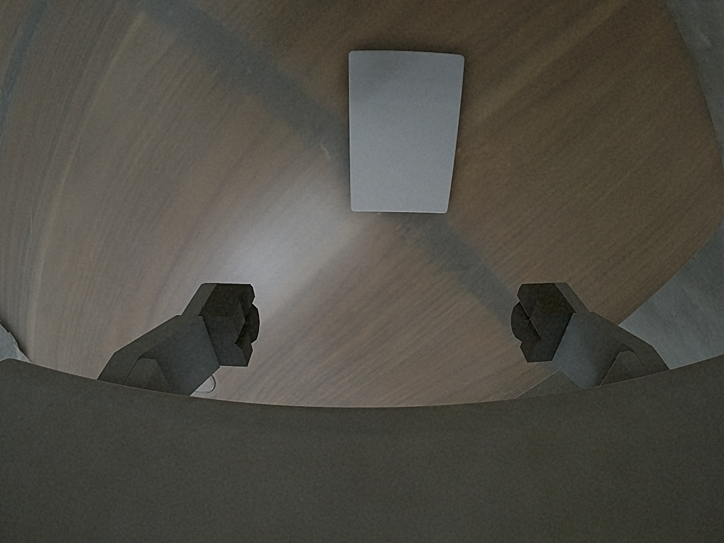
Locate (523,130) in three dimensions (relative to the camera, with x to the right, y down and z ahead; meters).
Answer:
(0.086, -0.075, 0.158)

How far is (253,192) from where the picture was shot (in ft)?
0.579

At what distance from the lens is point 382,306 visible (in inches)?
8.54

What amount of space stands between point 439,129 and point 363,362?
16.6 centimetres

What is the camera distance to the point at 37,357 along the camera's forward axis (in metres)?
0.262

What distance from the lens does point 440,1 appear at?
0.409ft

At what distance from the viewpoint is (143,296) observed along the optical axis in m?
0.213

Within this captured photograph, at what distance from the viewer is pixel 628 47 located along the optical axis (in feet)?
0.410

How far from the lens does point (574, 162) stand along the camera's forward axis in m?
0.165

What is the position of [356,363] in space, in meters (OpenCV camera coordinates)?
(-0.004, 0.068, 0.244)

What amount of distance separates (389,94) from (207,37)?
0.319 feet

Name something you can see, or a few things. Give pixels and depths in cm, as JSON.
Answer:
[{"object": "thin rectangular slab", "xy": [382, 111], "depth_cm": 14.9}]

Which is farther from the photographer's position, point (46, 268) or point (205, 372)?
point (46, 268)

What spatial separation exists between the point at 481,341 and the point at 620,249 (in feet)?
0.408

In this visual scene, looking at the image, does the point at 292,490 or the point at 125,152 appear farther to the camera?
the point at 125,152

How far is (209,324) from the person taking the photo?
0.258 feet

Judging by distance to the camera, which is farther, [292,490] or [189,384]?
[189,384]

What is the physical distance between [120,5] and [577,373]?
26.0 centimetres
